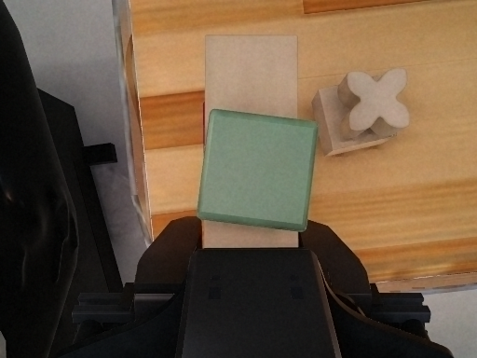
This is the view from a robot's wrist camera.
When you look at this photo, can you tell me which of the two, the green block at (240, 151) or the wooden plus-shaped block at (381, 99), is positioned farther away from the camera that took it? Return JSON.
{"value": "wooden plus-shaped block"}
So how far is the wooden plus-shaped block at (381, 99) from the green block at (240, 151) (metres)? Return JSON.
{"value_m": 0.100}
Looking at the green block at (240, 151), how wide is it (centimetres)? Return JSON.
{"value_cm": 2.9}
